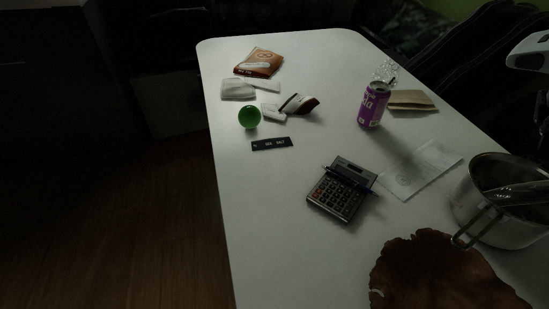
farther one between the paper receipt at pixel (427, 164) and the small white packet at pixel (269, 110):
The small white packet.
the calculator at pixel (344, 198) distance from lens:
55.2 centimeters.
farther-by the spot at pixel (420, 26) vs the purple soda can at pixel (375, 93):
74.2 centimeters.
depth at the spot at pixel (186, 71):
152.3 centimeters.
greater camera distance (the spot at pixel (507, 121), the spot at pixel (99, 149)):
The spot at pixel (99, 149).
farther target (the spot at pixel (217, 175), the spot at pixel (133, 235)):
The spot at pixel (133, 235).
